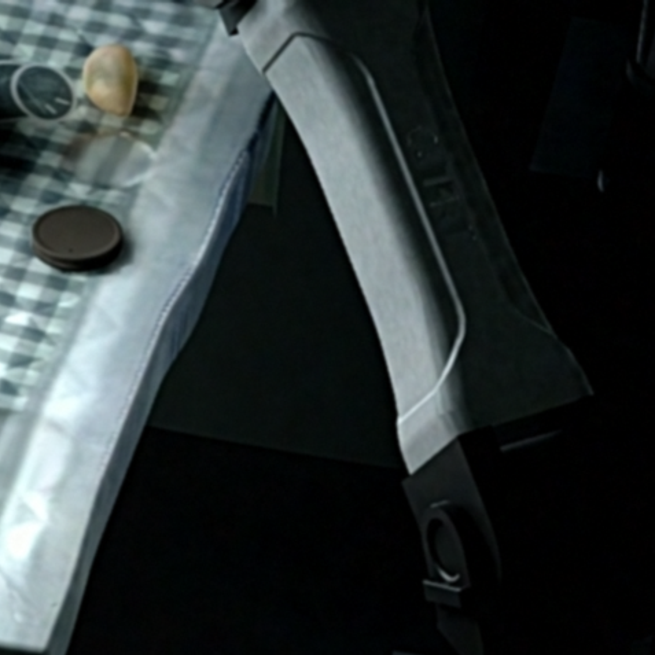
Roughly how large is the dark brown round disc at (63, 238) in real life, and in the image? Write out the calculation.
Physical size ~ 4.2 cm
Edge pixels: (31, 238), (121, 238)
Apparent size = 121 - 31 = 90 px
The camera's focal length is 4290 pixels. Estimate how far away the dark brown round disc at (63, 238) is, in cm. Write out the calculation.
Depth = focal length * physical size / apparent size = 4290 * 4.2 / 90 = 200.2 cm
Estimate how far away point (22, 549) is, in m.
1.829
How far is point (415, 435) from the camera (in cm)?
165.7
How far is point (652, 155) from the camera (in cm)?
203.1
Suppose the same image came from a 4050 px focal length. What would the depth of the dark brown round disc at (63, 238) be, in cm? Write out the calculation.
Depth = focal length * physical size / apparent size = 4050 * 4.2 / 90 = 189.0 cm
